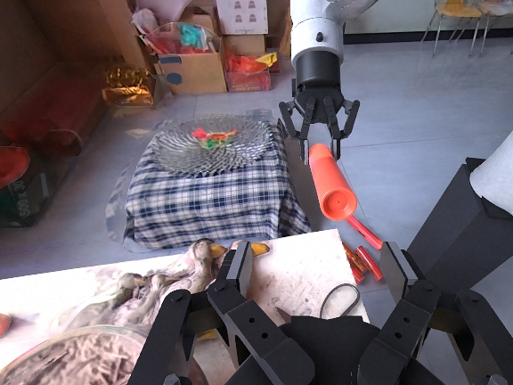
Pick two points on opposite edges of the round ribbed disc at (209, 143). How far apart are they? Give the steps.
Physical size ≈ 47.1 cm
Opposite edges: (153, 150), (269, 137)
Size in pixels = √((269 − 153)² + (150 − 137)²) = 117 px
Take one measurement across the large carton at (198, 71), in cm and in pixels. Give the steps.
Physical size ≈ 43.4 cm
Opposite edges: (167, 81), (226, 63)
Size in pixels = √((226 − 167)² + (81 − 63)²) = 62 px
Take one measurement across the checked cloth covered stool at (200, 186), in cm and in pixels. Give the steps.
Physical size ≈ 56.6 cm
Opposite edges: (127, 195), (292, 176)
Size in pixels = √((292 − 127)² + (195 − 176)²) = 166 px
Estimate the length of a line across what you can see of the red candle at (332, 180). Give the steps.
Physical size ≈ 3.6 cm
Opposite edges: (316, 188), (343, 175)
Size in pixels = √((343 − 316)² + (188 − 175)²) = 30 px
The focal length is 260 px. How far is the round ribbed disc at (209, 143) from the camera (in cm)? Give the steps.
Distance from the camera = focal length × physical size / size in pixels = 260 × 47.1 / 117 = 104.7 cm
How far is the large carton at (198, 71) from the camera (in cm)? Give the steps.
Distance from the camera = focal length × physical size / size in pixels = 260 × 43.4 / 62 = 182.0 cm
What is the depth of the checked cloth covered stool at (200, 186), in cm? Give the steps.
Distance from the camera = focal length × physical size / size in pixels = 260 × 56.6 / 166 = 88.7 cm
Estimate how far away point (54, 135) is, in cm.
130.1
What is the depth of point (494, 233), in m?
0.559
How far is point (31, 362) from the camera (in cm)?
22.0
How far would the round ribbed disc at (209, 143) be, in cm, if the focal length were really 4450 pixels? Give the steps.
Distance from the camera = focal length × physical size / size in pixels = 4450 × 47.1 / 117 = 1791.4 cm
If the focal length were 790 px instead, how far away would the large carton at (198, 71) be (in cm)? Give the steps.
Distance from the camera = focal length × physical size / size in pixels = 790 × 43.4 / 62 = 553.0 cm
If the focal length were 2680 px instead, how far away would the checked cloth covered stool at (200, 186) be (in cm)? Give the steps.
Distance from the camera = focal length × physical size / size in pixels = 2680 × 56.6 / 166 = 913.8 cm
